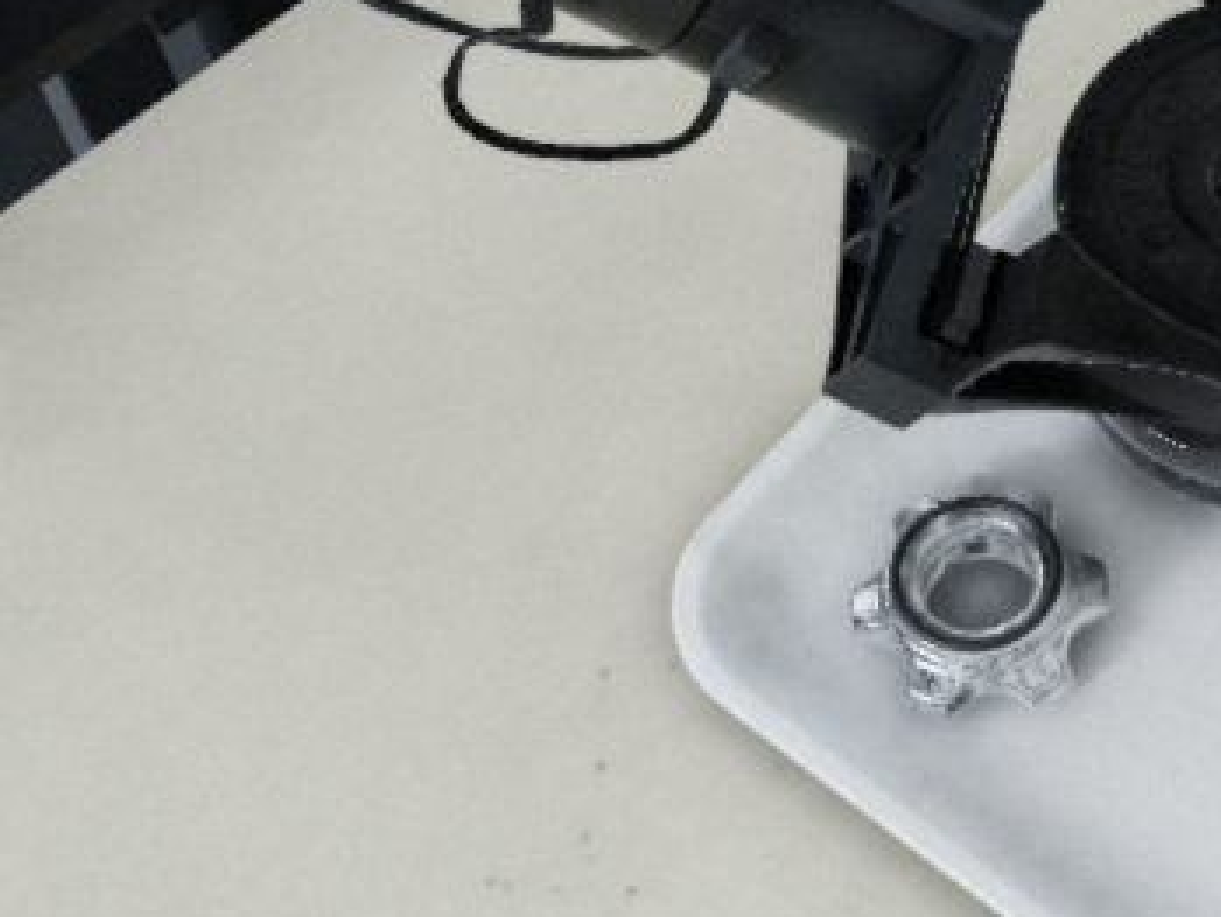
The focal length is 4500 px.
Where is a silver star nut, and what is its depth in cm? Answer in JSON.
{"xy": [974, 526], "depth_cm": 96.3}
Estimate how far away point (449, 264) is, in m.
1.032
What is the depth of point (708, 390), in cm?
100.8
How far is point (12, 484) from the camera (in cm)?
100.7
